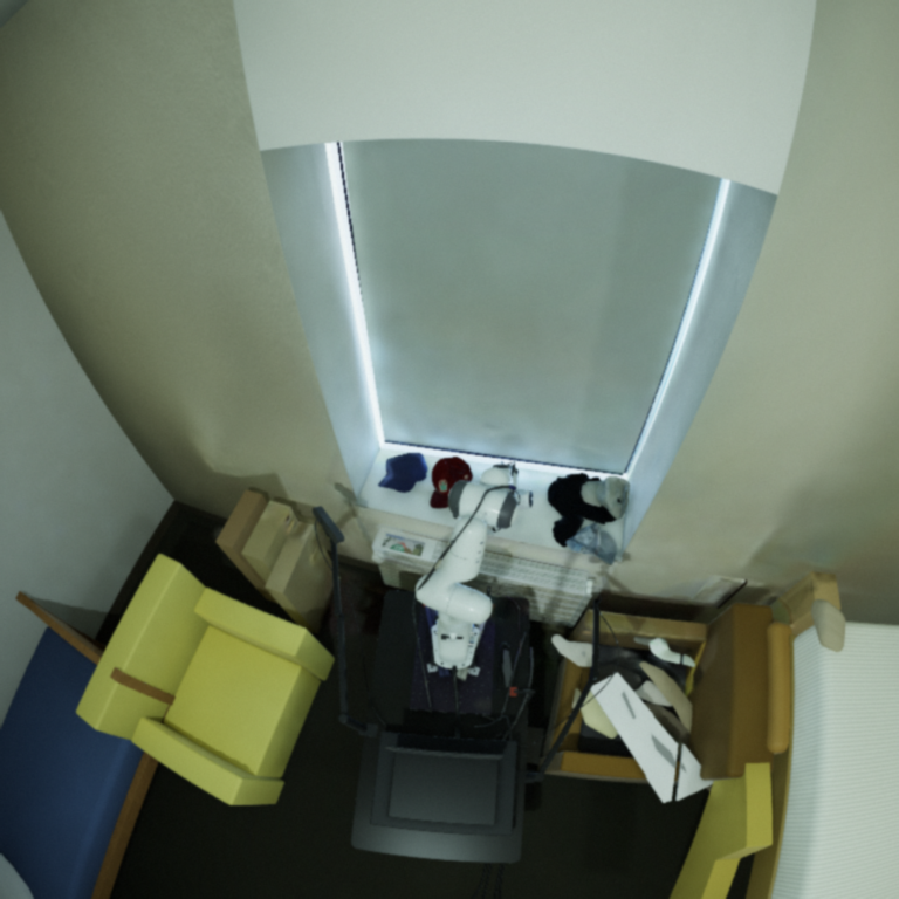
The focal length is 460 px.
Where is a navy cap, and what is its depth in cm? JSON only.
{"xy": [400, 477], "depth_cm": 214.9}
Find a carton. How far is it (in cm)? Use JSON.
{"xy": [267, 548], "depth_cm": 207.9}
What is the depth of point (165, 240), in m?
1.239
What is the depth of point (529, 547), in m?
2.031
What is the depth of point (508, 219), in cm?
135.2
